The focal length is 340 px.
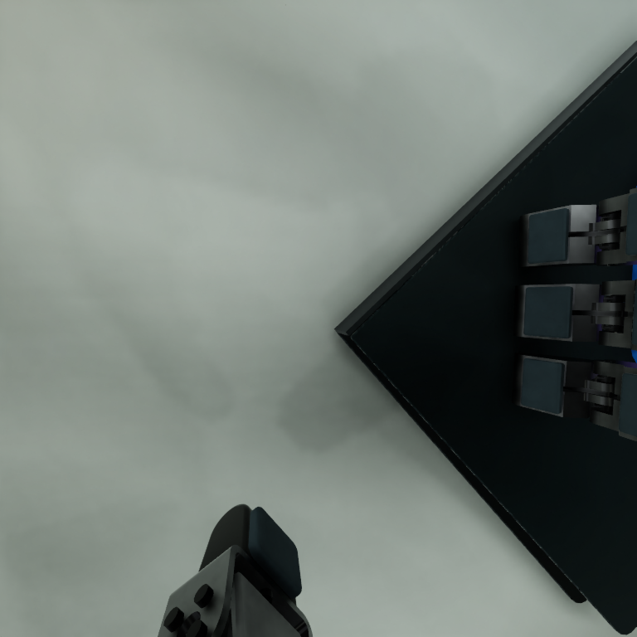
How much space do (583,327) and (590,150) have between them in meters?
0.099

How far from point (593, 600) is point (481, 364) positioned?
0.153 meters

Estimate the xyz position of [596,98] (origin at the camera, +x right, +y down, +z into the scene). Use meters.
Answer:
(0.142, -0.113, 0.174)

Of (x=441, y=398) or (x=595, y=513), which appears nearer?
(x=441, y=398)

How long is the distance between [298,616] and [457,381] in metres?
0.113

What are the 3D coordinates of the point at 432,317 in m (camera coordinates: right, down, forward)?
(0.053, -0.001, 0.159)

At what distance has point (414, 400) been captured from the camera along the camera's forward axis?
15.9cm

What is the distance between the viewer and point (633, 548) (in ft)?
0.631

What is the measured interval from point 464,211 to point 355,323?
0.083 meters

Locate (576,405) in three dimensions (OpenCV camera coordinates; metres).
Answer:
(0.111, 0.037, 0.146)

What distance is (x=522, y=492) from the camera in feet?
0.572

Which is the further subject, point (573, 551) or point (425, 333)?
point (573, 551)

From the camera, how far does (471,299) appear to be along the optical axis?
163 millimetres

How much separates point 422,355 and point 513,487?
0.285ft

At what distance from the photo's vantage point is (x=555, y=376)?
0.480 ft

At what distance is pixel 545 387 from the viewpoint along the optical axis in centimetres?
15.0

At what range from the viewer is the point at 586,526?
18.4 cm

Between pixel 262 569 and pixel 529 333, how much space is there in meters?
0.141

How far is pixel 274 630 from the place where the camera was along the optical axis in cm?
7.9

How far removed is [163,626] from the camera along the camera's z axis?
77 millimetres
